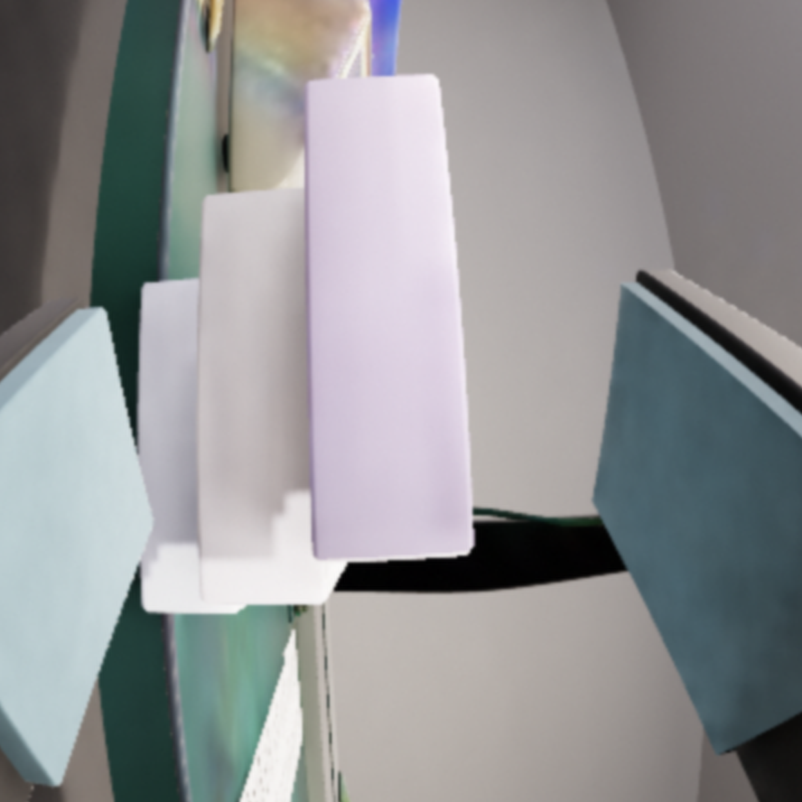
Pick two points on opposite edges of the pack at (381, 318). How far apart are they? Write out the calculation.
Physical size ≈ 3.0 cm
Opposite edges: (306, 321), (461, 315)
Apparent size = sqrt((461 - 306)^2 + (321 - 315)^2) = 155 px
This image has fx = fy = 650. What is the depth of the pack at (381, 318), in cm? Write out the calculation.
Depth = focal length * physical size / apparent size = 650 * 3.0 / 155 = 12.6 cm
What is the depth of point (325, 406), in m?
0.122
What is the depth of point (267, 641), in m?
0.393
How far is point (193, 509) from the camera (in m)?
0.187
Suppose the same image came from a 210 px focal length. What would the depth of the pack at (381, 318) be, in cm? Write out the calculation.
Depth = focal length * physical size / apparent size = 210 * 3.0 / 155 = 4.1 cm
